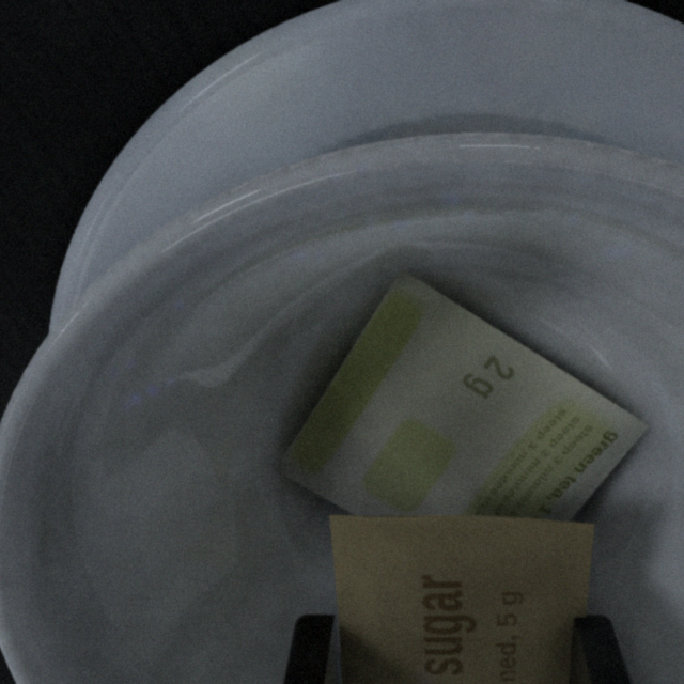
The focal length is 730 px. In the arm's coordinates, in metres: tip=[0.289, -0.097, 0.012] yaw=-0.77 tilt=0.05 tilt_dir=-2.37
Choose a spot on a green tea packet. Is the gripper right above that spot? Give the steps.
Green tea packet: pixel (448, 387)
Going straight down, the gripper lands at: (451, 542)
Gap right in the picture ≈ -0.002 m
Gap up in the picture ≈ 0.040 m
Picture right, in the arm's axes = (cos(yaw), sin(yaw)) = (cos(-0.77), sin(-0.77)) = (0.718, -0.696)
Picture up, in the arm's axes = (-sin(yaw), cos(yaw)) = (0.696, 0.718)
Move = gap right * picture right + gap up * picture up = -0.002 * (0.718, -0.696) + 0.040 * (0.696, 0.718) = (0.026, 0.030) m
Goal = tip + move = (0.289, -0.097) + (0.026, 0.030) = (0.315, -0.067) m
Length of the move = sqrt(0.026^2 + 0.030^2) = 0.040 m
Lined up (within 0.02 m)? 0.040 >= 0.02, so no
